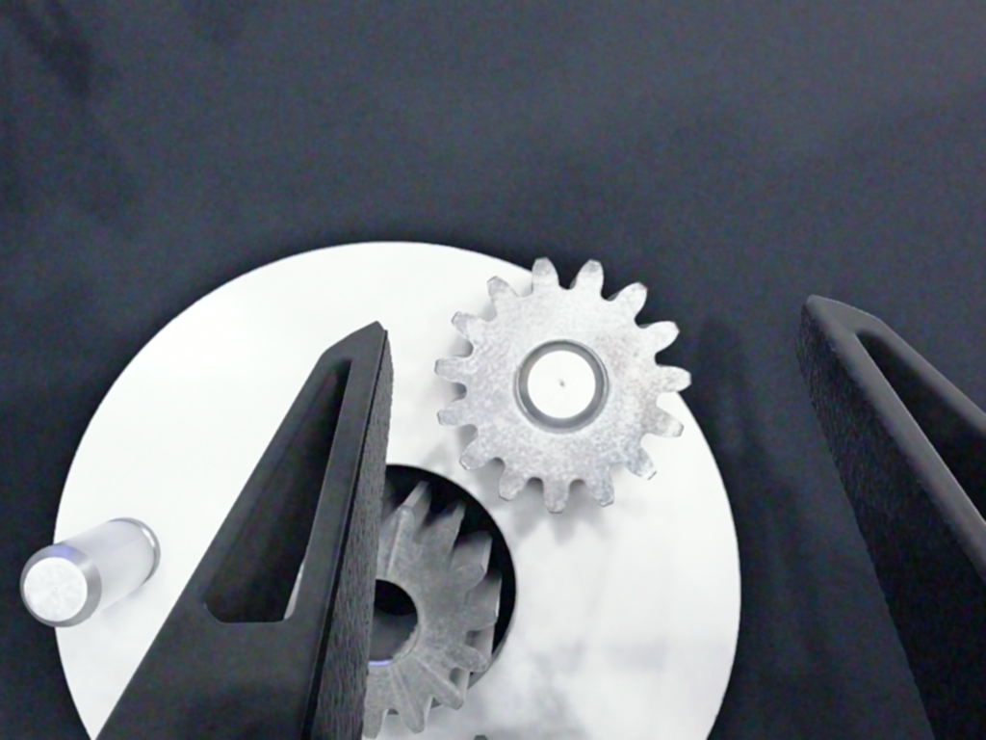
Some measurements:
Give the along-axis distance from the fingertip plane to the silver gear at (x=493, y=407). 0.6 centimeters
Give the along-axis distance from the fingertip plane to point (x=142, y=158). 6.5 centimeters
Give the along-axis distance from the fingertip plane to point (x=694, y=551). 0.6 centimeters
